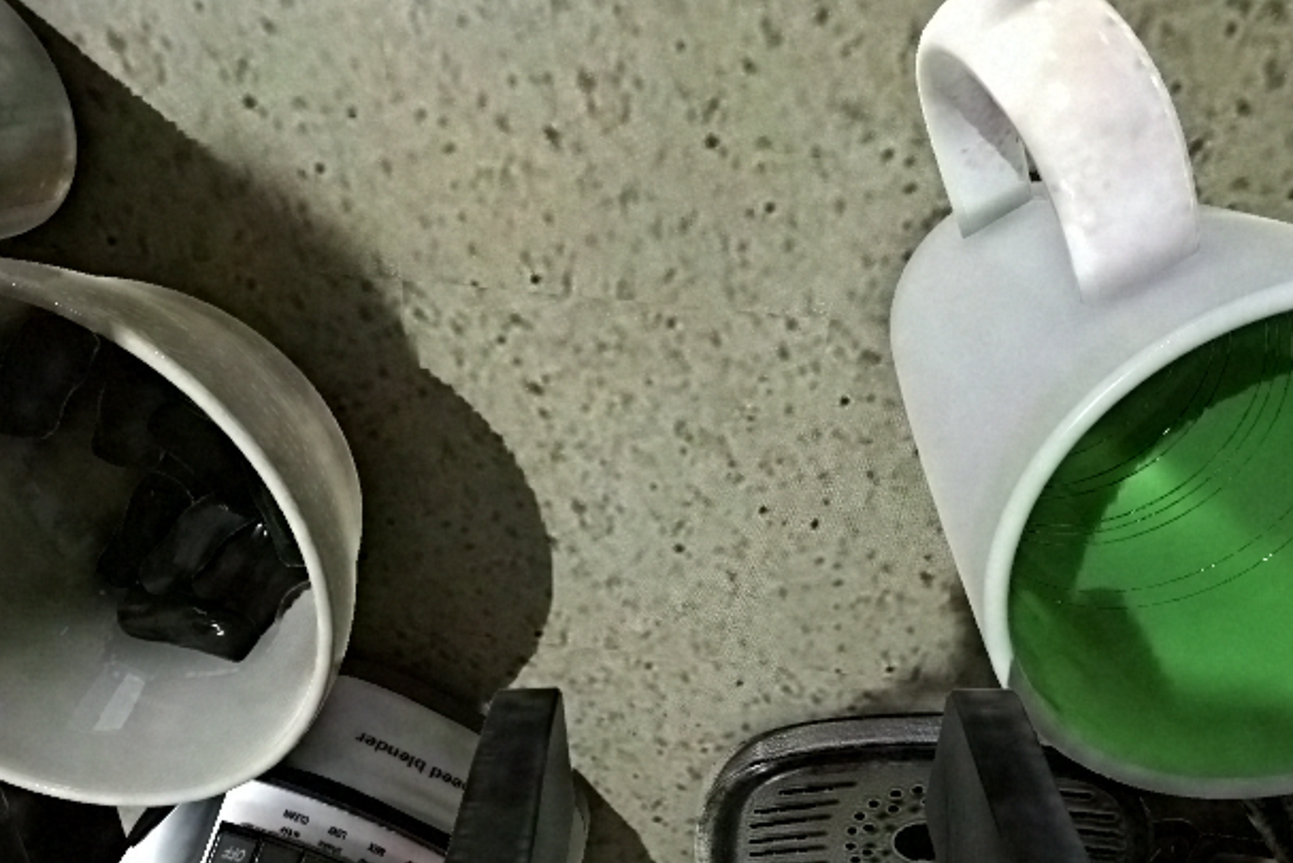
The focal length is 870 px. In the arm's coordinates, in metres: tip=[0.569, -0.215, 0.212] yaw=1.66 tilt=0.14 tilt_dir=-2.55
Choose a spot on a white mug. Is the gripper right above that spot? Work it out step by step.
White mug: pixel (1245, 525)
Spot straight below the gripper: (753, 318)
Offset right in the picture: about 0.104 m
Offset up in the picture: about -0.018 m
Picture right, in the arm's axes = (cos(yaw), sin(yaw)) = (cos(1.66), sin(1.66)) = (-0.089, 0.996)
Picture up, in the arm's axes = (-sin(yaw), cos(yaw)) = (-0.996, -0.089)
Move = offset right * picture right + offset up * picture up = 0.104 * (-0.089, 0.996) + (-0.018) * (-0.996, -0.089) = (0.009, 0.105) m
Goal = tip + move = (0.569, -0.215) + (0.009, 0.105) = (0.578, -0.110) m
Distance to move = sqrt(0.009^2 + 0.105^2) = 0.105 m
Lined up (within 0.02 m)? 0.105 >= 0.02, so no
